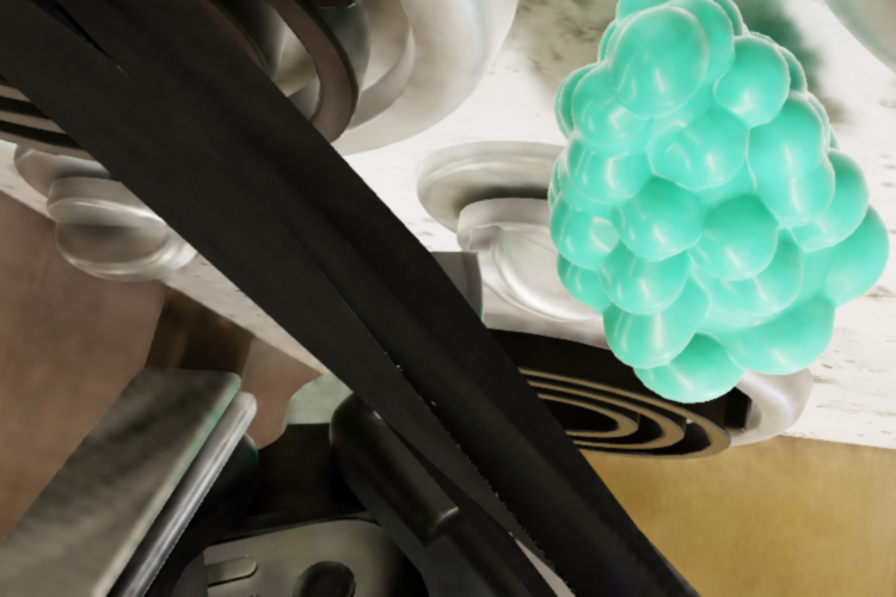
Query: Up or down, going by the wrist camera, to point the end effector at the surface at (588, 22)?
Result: Up
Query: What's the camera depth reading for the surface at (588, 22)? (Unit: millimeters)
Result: Around 173 millimeters
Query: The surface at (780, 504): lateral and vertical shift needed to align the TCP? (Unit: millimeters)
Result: Right: 57 millimeters, then down: 146 millimeters
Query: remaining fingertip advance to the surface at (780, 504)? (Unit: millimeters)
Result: Around 171 millimeters
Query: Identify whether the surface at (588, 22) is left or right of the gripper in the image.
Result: Left
